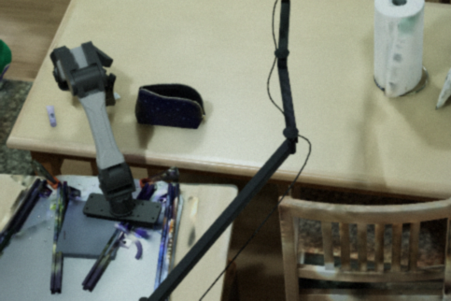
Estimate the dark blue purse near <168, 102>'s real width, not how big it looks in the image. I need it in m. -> 0.13 m
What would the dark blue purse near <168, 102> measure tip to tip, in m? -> 0.19 m
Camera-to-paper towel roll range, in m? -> 3.92 m
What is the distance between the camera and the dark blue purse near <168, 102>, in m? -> 3.84 m
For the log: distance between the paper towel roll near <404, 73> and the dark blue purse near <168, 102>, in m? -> 0.66 m
